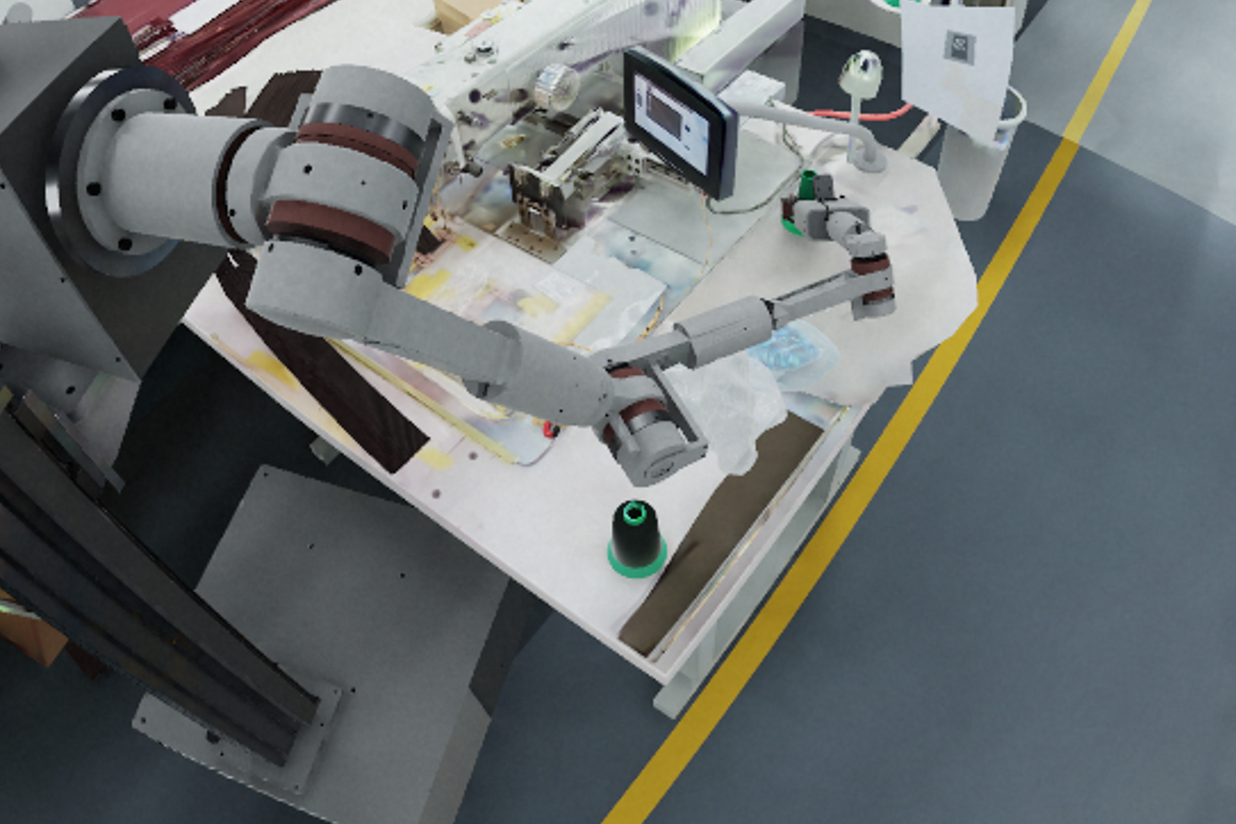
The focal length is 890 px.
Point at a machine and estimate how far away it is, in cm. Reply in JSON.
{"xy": [602, 162], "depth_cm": 133.5}
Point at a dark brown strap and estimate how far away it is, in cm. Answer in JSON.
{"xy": [413, 445], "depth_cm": 111.3}
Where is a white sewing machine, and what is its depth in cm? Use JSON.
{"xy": [522, 62], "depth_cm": 119.4}
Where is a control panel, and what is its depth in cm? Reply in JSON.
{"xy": [649, 112], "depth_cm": 113.6}
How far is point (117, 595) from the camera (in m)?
0.83
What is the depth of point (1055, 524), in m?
1.91
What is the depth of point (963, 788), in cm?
157.7
